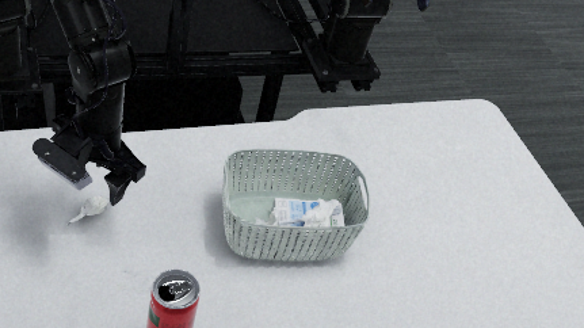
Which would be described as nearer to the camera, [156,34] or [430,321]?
[430,321]

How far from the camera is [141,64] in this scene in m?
1.421

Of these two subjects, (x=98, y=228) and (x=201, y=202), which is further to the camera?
(x=201, y=202)

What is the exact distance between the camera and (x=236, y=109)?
5.843 feet

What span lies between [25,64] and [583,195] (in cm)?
191.1

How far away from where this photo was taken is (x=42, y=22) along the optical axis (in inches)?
56.62

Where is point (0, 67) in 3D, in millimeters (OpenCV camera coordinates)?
(-452, -150, 1224)

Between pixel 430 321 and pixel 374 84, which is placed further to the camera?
pixel 374 84

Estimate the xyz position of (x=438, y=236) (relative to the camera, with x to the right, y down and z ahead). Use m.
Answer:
(0.237, 0.117, 1.253)

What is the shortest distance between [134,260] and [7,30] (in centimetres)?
40.5

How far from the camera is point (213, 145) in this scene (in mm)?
1296

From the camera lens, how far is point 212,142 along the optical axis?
130.0 centimetres

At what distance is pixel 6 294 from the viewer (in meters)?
1.028

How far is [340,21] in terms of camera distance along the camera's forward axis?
54.97 inches

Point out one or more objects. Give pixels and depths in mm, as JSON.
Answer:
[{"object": "green basket", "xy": [237, 235], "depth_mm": 1094}]

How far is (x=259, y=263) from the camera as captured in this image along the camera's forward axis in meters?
1.144

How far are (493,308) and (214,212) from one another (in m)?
0.449

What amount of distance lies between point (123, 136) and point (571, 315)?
76.1 cm
